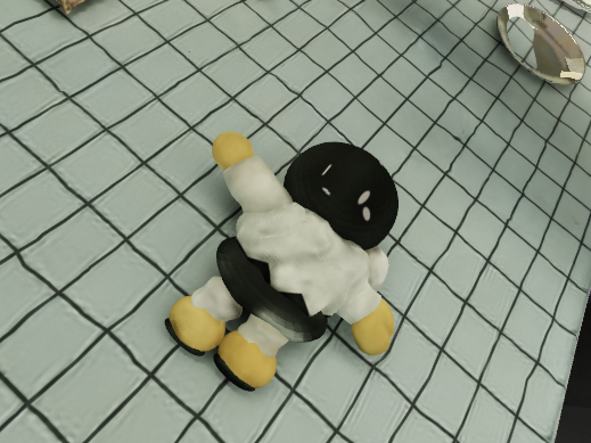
Input: Estimate, in the real 3D scene, the distance from the spot at pixel column 197, row 78 to the plate at column 556, row 41. Answer in a sentence.
Output: They're about 47.1 centimeters apart.
Input: How far back from the lens is the plate at column 556, row 41? Tell me briefly.
Output: Somewhere near 46.1 centimeters.
Input: Which is the more faraway one, the plush doll at column 322, row 257 or the spot at pixel column 222, row 47? Answer in a sentence.
Output: The spot at pixel column 222, row 47 is further.
Input: What distance separates the spot at pixel column 140, row 158 from the camera? Tell me briefly.
Output: Roughly 27.3 centimeters.
Input: How much is the distance from the spot at pixel column 444, row 248 to the plush doll at column 322, row 257? Tell me briefly.
Output: About 15.1 centimeters, straight-line.
